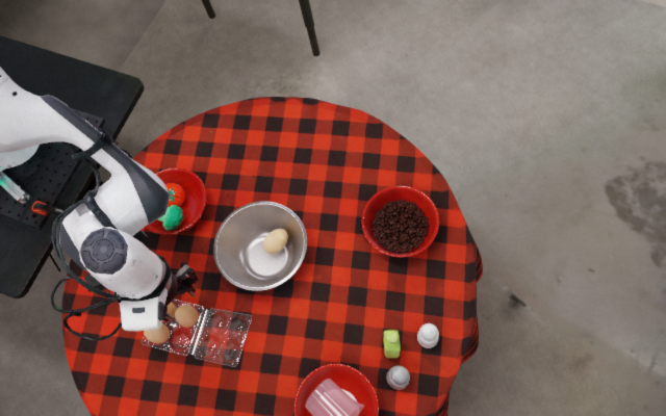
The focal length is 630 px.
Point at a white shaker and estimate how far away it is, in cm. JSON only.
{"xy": [432, 334], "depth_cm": 121.8}
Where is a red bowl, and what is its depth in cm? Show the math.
Pixel: (386, 193)
Edge pixels: (362, 221), (438, 221)
Size in pixels = 438 - 362 = 76 px
Physical size ≈ 16.2 cm
Depth = focal length * physical size / size in pixels = 630 * 16.2 / 76 = 134.3 cm
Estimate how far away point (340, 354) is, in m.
1.292
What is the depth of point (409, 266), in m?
1.350
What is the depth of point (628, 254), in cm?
205.8
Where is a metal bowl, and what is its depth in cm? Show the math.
Pixel: (244, 273)
Edge pixels: (226, 279), (294, 212)
Size in pixels = sqrt((294 - 226)^2 + (279 - 212)^2) = 95 px
Physical size ≈ 20.0 cm
Depth = focal length * physical size / size in pixels = 630 * 20.0 / 95 = 132.6 cm
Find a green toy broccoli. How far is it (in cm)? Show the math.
Pixel: (176, 212)
Edge pixels: (164, 227), (180, 208)
Size in pixels = sqrt((180 - 164)^2 + (227 - 208)^2) = 25 px
Physical size ≈ 5.7 cm
Depth = focal length * physical size / size in pixels = 630 * 5.7 / 25 = 143.6 cm
